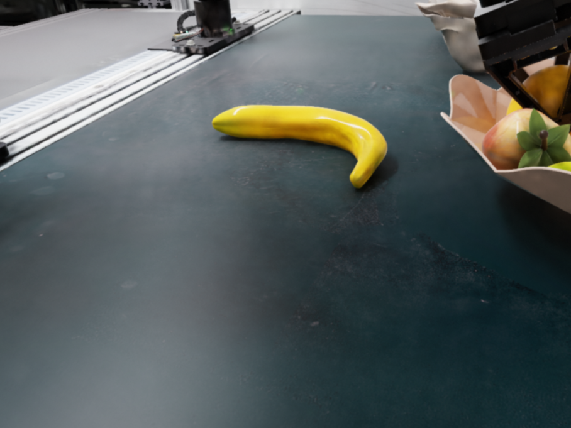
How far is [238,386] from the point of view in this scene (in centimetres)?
23.3

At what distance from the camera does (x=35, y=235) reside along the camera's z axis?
362mm

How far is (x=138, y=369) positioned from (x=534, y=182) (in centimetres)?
24.1

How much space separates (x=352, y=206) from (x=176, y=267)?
5.44 inches

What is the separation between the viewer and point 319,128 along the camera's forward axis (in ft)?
1.518

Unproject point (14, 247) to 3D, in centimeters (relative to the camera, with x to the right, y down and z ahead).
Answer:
(-19.0, 2.4, 34.9)

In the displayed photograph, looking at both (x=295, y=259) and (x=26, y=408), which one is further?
(x=295, y=259)

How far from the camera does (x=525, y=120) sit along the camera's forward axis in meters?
0.302

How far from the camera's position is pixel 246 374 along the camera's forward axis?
23.9 centimetres

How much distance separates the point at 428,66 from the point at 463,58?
0.061 meters

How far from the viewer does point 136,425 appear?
219 millimetres

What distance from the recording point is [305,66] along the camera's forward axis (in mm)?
721

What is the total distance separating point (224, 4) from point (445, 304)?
73.0 cm

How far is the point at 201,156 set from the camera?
46.4 centimetres

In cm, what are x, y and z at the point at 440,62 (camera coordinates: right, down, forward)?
(22.3, -21.8, 70.0)

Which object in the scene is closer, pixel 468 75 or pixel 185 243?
pixel 185 243

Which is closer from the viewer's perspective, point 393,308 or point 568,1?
point 393,308
